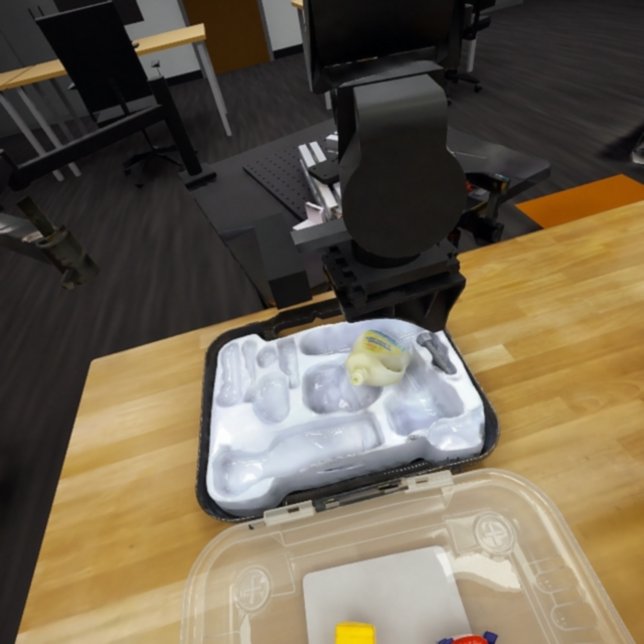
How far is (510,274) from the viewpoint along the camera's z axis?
50.0 centimetres

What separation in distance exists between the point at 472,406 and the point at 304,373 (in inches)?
6.70

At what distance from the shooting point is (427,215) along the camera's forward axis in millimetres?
167

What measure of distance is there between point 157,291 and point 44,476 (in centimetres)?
92.3

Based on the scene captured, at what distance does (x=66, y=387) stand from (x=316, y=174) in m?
1.450

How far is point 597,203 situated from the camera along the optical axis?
171.6 cm

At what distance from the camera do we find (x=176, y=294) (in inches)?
69.85

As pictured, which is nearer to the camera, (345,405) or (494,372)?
(345,405)

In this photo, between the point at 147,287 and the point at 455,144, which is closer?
the point at 455,144

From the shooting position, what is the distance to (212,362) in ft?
1.452

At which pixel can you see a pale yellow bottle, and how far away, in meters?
(365, 363), 0.339 meters

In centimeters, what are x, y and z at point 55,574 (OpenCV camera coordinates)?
(-25.3, 23.9, 33.4)

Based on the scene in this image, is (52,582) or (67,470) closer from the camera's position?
(52,582)

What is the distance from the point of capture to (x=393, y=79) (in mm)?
167

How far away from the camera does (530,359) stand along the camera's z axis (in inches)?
15.95

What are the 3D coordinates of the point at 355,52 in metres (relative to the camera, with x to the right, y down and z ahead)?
(0.018, -0.142, 0.185)

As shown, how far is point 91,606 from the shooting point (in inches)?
12.30

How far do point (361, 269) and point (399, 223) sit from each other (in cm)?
10.0
